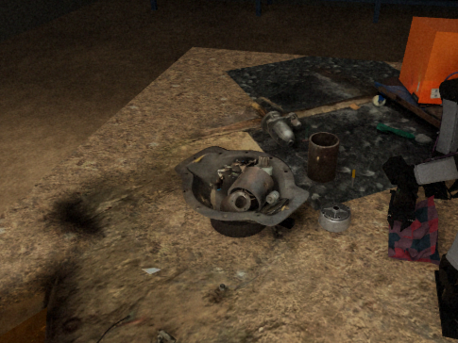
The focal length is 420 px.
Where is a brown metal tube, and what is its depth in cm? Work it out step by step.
Position in the image: (324, 173)
Edges: (321, 182), (324, 132)
Span in pixels = sqrt((324 - 321)^2 + (182 - 132)^2) = 50 px
Actual span ≈ 19.1 cm
Distance = focal length * actual span / span in pixels = 420 * 19.1 / 50 = 160.4 cm
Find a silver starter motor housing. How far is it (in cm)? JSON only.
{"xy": [286, 125], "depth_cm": 177.5}
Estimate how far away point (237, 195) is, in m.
1.225
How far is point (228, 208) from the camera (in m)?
1.242
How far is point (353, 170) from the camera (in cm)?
163.4
